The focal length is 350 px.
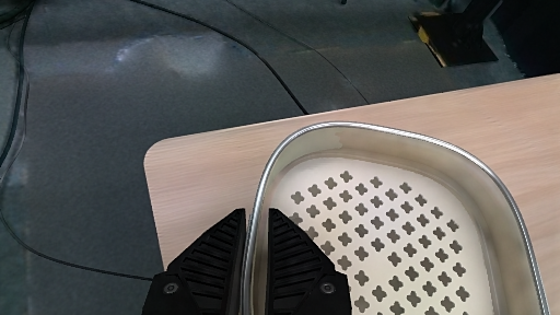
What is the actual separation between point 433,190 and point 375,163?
39mm

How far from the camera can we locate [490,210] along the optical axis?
7.90 inches

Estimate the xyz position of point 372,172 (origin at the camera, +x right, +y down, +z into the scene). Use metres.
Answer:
(0.056, 0.009, 0.212)

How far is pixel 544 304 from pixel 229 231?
0.491 ft

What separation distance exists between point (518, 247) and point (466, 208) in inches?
1.40

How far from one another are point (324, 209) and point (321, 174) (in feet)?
0.070

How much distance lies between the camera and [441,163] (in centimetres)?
21.0

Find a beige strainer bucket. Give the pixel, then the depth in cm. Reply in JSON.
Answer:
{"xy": [305, 143], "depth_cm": 19.7}

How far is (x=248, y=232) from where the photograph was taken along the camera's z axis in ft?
0.513

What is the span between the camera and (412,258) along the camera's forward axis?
19.1cm

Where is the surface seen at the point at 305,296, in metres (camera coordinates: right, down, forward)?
(0.009, 0.048, 0.120)

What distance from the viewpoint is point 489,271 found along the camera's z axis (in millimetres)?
194

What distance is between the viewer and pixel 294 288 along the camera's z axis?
125 mm

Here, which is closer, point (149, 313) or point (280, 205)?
point (149, 313)

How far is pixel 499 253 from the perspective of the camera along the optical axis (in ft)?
0.635

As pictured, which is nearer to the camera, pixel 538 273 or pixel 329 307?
pixel 329 307

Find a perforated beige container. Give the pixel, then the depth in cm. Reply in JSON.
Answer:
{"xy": [510, 284], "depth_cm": 18.3}

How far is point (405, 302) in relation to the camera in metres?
0.178
